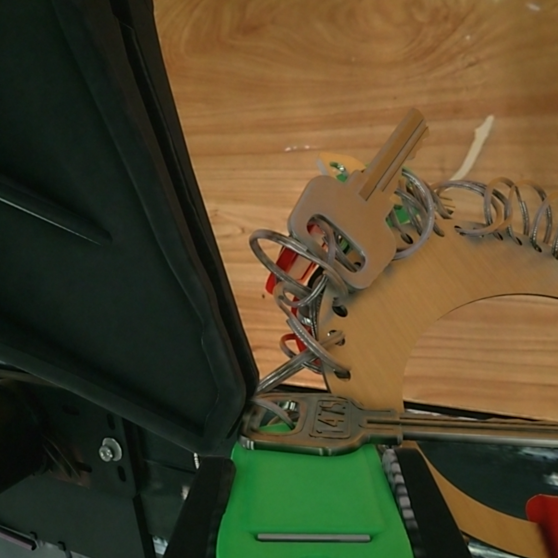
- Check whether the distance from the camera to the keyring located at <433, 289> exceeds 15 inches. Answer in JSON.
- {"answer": false}
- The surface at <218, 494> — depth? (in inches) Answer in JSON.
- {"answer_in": 3.4}
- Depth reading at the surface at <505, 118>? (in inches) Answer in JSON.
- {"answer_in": 10.2}
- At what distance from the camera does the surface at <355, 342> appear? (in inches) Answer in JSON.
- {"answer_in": 5.4}
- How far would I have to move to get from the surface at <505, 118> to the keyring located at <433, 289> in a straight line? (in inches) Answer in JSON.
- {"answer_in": 4.9}
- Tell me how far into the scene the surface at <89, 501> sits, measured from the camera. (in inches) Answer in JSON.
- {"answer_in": 18.1}
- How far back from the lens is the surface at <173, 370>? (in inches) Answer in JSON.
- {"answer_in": 4.3}
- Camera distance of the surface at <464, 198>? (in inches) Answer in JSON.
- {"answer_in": 10.9}
